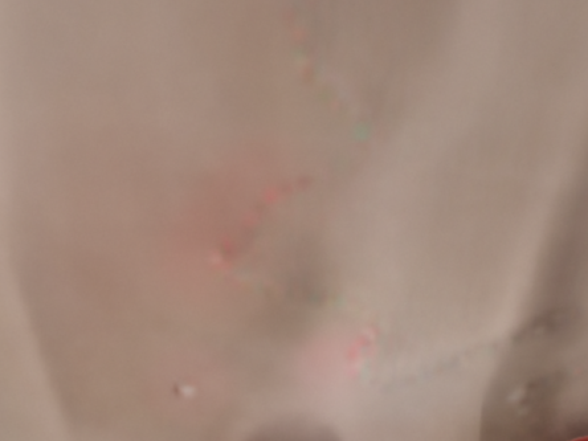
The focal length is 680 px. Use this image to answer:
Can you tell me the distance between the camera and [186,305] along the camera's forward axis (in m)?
0.09

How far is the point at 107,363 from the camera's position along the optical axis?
0.09m

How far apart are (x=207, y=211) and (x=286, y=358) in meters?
0.02

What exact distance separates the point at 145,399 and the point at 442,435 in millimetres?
43

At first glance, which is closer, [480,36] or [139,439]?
[480,36]

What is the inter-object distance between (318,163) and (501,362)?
39 mm

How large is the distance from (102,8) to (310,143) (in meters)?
0.03

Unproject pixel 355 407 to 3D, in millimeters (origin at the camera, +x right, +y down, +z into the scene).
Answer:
(9, 26, 94)

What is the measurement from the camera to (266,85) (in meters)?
0.07

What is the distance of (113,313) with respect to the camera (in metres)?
0.09

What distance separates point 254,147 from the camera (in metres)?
0.08

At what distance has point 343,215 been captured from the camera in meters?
0.08

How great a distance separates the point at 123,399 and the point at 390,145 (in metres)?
0.05

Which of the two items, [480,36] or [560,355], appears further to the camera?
[560,355]

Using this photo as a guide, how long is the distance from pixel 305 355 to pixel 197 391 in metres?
0.02

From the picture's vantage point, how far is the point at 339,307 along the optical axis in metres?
0.09

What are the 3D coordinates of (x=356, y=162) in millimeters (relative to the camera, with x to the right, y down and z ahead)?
(7, -7, 77)

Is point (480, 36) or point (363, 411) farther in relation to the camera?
point (363, 411)

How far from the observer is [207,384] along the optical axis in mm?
91

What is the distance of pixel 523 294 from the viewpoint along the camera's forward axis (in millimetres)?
87

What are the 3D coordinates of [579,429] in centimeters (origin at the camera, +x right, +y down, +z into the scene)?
(4.1, 3.0, 9.8)
